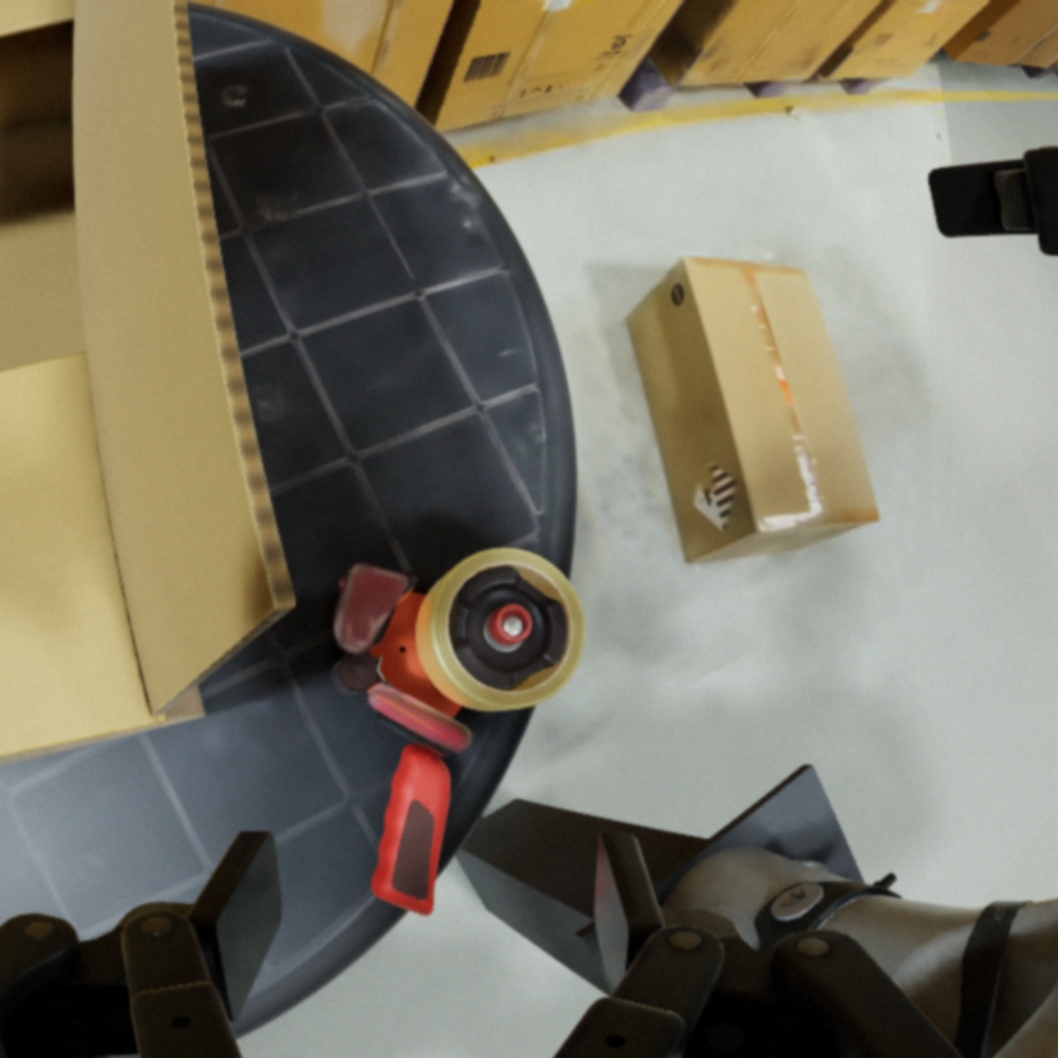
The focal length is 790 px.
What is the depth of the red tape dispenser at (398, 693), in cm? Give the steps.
Actual size ≈ 19.2 cm
Opposite edges: (373, 566), (435, 881)
Apparent size = √((435 − 373)² + (881 − 566)²) = 321 px
Depth = focal length × actual size ÷ apparent size = 790 × 19.2 ÷ 321 = 47.3 cm
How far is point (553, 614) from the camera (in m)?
0.48
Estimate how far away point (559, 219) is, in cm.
145.6
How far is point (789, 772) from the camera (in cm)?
138.3
